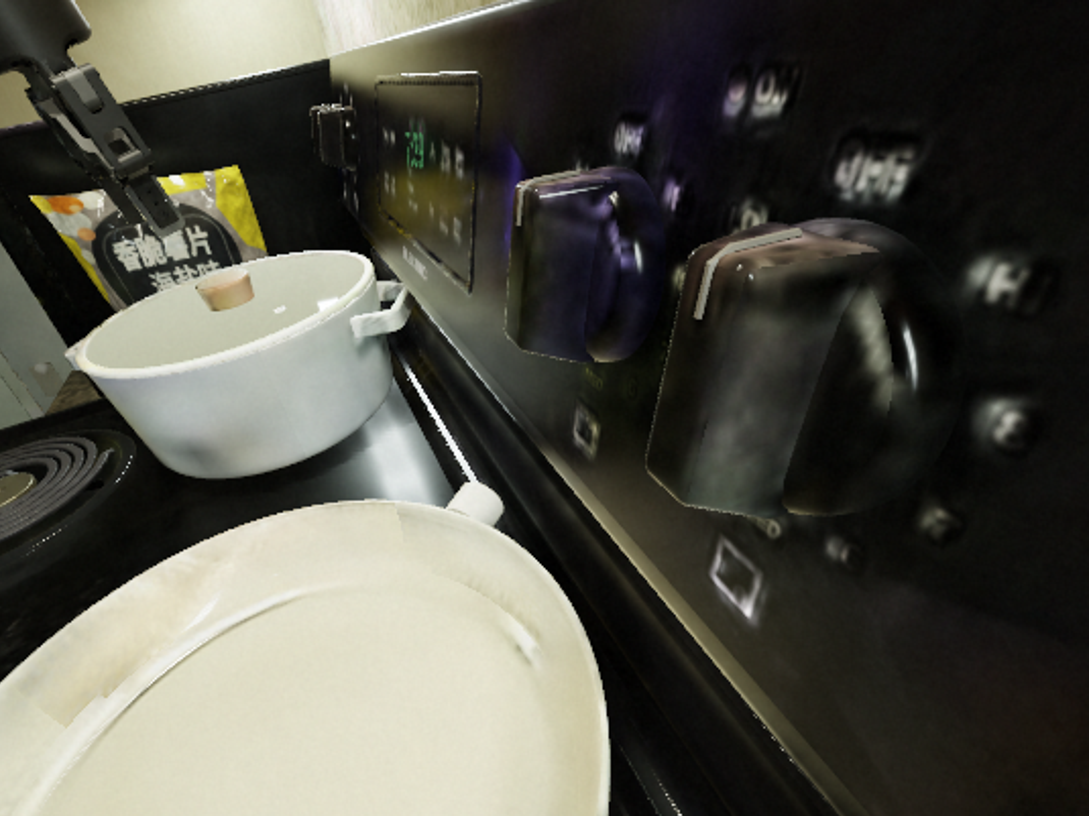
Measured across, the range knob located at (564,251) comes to 0.040 m.
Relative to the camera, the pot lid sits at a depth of 0.475 m.
